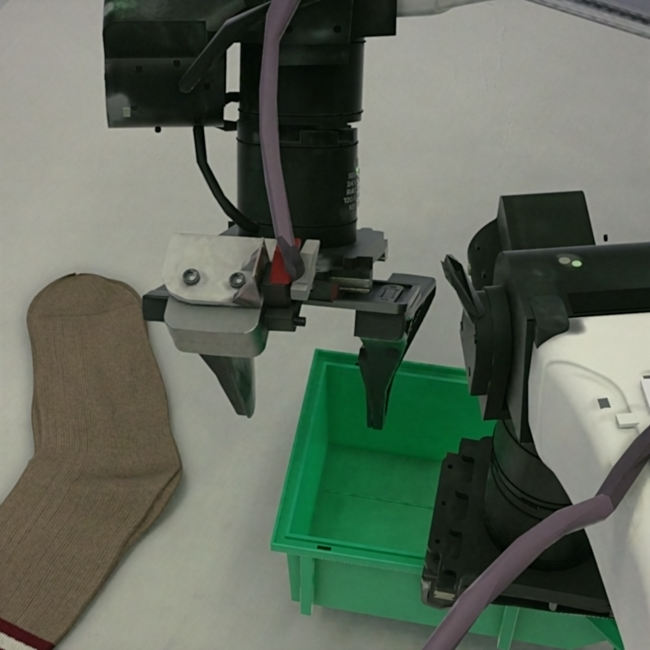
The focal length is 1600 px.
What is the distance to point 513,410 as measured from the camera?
0.60 meters

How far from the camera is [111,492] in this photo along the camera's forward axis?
94.0 centimetres

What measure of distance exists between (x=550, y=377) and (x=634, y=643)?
107 millimetres

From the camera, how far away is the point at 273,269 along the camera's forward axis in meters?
0.64

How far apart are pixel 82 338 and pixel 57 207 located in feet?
0.42

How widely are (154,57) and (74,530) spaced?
338 mm

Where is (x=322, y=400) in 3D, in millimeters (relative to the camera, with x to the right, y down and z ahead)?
(-2, 41, 859)

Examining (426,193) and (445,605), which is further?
(426,193)

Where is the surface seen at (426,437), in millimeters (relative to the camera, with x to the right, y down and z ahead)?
(56, 63, 890)

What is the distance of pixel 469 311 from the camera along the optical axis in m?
0.59

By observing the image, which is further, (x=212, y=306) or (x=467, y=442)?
(x=467, y=442)

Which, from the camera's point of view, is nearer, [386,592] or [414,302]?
[414,302]

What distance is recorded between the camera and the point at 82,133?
45.40 inches

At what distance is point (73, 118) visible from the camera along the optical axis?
3.815 ft

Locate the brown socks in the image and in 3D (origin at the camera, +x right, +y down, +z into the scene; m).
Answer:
[89, 411], at (-0.145, 0.053, 0.984)

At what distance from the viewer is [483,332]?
587 mm

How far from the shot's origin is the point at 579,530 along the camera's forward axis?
2.246 ft

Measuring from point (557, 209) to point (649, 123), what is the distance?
0.51 metres
